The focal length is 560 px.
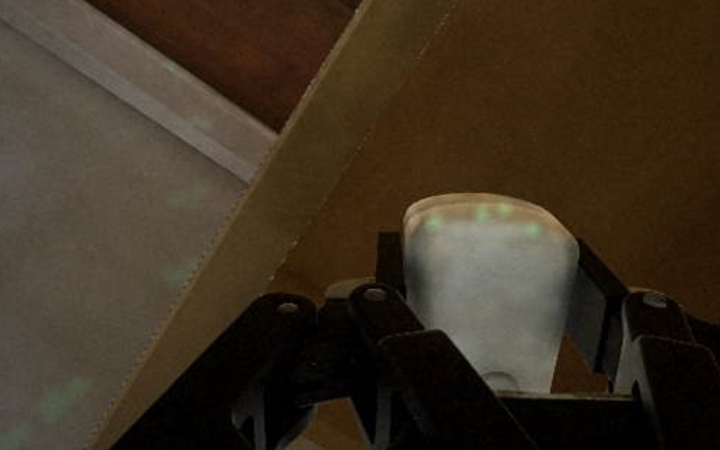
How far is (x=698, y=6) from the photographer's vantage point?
0.28 m

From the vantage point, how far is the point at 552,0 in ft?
0.93

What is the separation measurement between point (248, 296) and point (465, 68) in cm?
19.5

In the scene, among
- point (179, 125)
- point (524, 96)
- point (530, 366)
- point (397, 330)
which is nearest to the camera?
point (397, 330)

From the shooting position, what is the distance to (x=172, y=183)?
1.942ft

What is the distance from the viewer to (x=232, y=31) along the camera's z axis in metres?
0.82

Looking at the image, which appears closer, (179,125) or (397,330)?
(397,330)

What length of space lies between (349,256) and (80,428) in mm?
167

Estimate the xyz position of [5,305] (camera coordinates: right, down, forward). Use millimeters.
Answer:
(-207, 47, 340)

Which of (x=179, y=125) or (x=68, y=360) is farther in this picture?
(x=179, y=125)

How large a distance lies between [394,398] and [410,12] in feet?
0.28

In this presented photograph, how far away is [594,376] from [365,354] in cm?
28.1

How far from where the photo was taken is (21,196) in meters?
0.43

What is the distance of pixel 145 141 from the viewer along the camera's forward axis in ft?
2.09

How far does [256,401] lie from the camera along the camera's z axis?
101mm

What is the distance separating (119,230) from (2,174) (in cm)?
9.3

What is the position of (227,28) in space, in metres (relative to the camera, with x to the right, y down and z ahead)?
(-0.196, -0.290, 0.820)

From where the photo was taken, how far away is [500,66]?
0.973ft

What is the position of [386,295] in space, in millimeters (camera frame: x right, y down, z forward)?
(6, 15, 124)

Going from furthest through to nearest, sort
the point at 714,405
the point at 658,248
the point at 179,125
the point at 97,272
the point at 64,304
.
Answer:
the point at 179,125, the point at 97,272, the point at 64,304, the point at 658,248, the point at 714,405

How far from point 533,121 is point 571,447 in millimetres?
245

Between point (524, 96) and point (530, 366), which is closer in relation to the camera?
point (530, 366)

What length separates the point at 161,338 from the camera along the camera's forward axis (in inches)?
6.34
